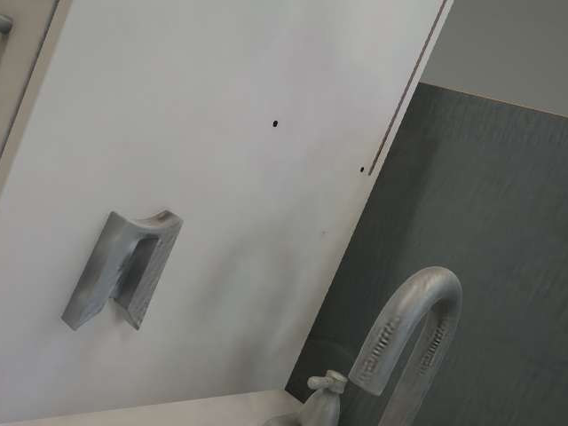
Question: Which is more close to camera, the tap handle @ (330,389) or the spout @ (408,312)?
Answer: The spout

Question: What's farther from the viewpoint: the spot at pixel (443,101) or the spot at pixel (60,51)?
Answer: The spot at pixel (443,101)

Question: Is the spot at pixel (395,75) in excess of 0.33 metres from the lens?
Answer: Yes

